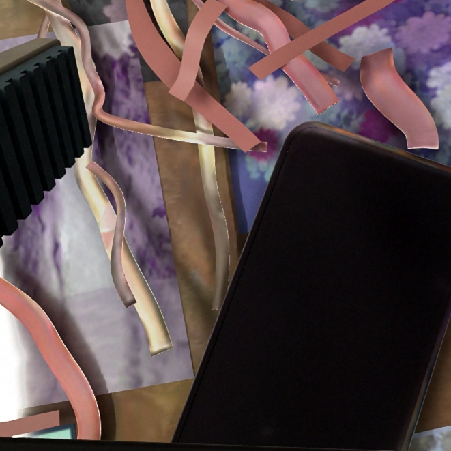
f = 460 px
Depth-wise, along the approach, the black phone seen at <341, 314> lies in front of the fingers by 2.5 centimetres.
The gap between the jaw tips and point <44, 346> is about 14.8 centimetres.
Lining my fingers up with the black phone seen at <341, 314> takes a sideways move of 2.0 centimetres right.
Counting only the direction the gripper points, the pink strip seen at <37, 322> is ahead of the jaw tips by 3.0 centimetres.
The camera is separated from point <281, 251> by 17.3 centimetres.
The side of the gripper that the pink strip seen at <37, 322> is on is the left.
